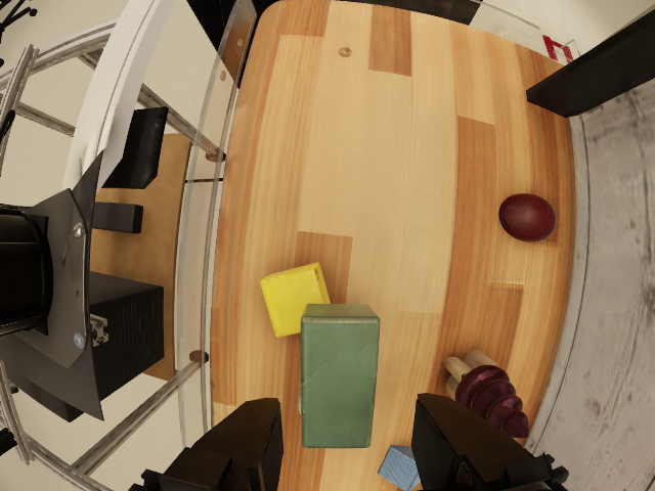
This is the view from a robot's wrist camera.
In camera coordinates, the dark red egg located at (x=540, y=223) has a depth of 14.6 centimeters.
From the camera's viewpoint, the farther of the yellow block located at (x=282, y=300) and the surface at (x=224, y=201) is the surface at (x=224, y=201).
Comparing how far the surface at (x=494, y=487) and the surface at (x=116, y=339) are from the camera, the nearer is the surface at (x=494, y=487).
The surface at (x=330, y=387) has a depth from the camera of 10.4 centimeters.
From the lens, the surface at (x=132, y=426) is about 33.4 centimeters away.
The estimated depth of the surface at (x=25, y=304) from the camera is 11.2 centimeters.
